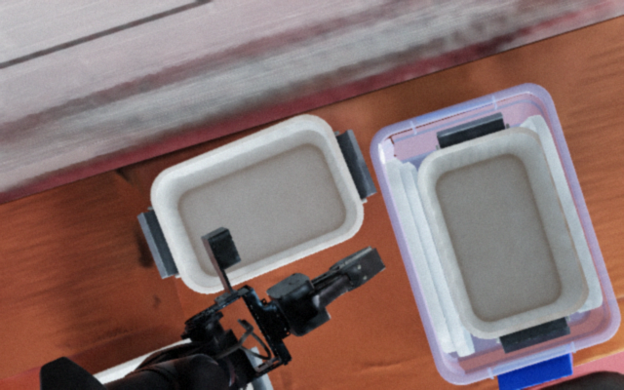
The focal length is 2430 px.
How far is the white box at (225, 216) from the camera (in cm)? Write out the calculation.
Real size ~ 28.4 cm
Edges: (149, 247), (364, 160)
Apparent size = sqrt((364 - 149)**2 + (247 - 160)**2) = 232 px
Depth = focal length * real size / apparent size = 2430 * 28.4 / 232 = 297.5 cm
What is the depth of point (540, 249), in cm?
308.9
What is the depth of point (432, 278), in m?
2.93
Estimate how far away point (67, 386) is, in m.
2.58
